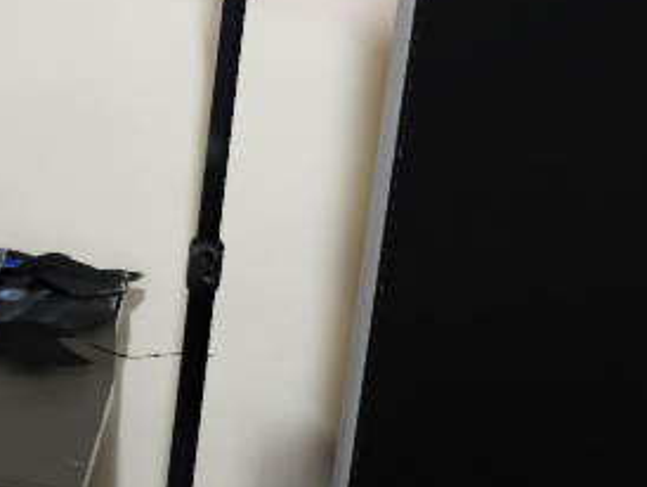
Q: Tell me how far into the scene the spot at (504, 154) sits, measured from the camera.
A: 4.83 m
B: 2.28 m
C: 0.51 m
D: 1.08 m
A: B: 2.28 m
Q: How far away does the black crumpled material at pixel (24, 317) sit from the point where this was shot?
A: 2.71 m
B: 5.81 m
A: A: 2.71 m
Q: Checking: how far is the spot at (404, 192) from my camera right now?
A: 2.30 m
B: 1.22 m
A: A: 2.30 m
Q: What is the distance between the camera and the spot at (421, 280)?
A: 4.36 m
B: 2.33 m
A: B: 2.33 m
